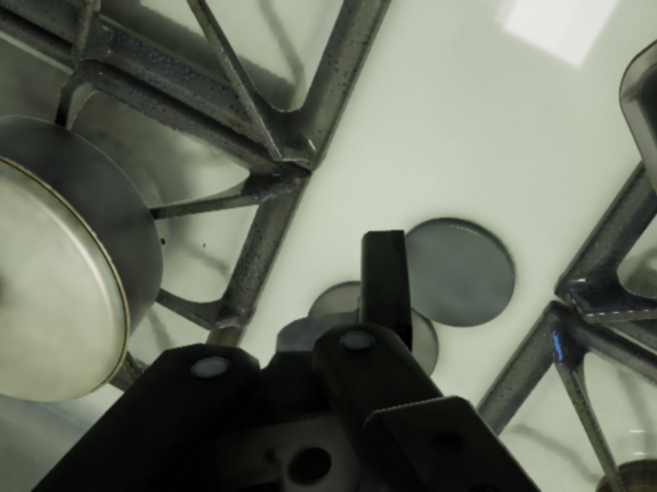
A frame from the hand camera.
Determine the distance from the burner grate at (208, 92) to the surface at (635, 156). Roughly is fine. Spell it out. Nine inches
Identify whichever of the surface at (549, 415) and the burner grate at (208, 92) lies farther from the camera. The surface at (549, 415)
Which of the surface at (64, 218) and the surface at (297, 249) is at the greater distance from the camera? The surface at (297, 249)
